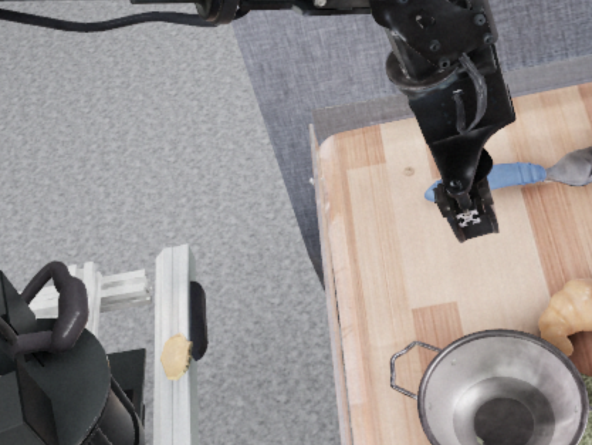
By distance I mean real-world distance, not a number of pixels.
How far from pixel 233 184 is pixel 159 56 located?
0.368 m

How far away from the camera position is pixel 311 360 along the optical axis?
4.455 ft

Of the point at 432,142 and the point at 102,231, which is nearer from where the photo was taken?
the point at 432,142

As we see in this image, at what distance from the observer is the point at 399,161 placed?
747mm

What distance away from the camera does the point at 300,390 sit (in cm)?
133.3

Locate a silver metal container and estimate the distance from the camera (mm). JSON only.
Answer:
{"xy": [455, 401], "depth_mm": 599}

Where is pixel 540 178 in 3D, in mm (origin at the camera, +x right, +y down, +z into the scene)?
(173, -31, 698)

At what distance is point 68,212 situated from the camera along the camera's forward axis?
1.627 m

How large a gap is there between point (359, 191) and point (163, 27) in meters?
1.221

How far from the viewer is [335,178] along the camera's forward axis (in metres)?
0.749

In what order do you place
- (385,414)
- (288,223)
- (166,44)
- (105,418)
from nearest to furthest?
(105,418), (385,414), (288,223), (166,44)

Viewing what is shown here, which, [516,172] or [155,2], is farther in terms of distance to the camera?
[516,172]

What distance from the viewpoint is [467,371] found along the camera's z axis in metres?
0.604

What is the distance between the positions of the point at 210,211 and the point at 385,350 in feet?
3.091

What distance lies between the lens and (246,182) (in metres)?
1.587

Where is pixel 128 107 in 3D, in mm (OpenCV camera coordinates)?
(-295, -202, 1755)

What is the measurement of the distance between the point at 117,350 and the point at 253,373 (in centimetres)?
21.4

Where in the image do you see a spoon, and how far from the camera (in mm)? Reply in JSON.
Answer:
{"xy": [588, 172], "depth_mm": 700}

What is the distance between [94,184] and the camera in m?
1.655
